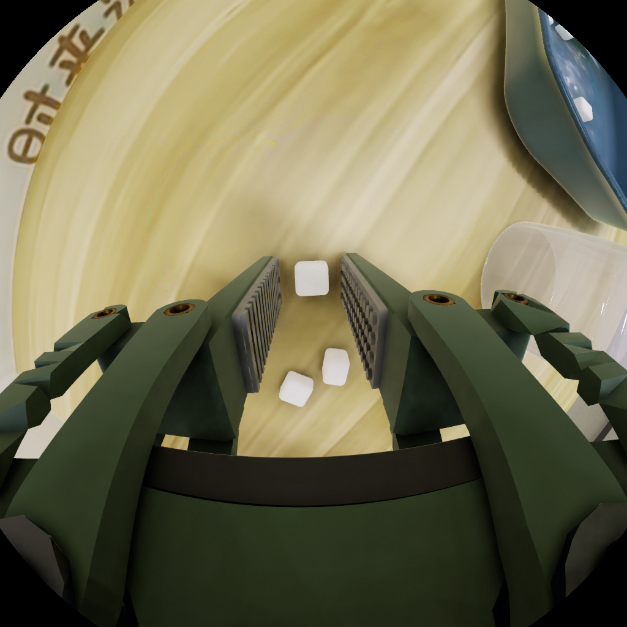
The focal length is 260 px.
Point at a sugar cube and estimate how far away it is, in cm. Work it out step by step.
Position in the image: (317, 278)
Edge pixels: (311, 260), (311, 295)
Apparent span = 295 - 260 = 35 px
Real span ≈ 1.7 cm
Depth = focal length * real span / apparent span = 260 * 1.7 / 35 = 12.6 cm
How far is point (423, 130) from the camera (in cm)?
10.9
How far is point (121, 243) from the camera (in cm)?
12.7
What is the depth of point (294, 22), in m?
0.08
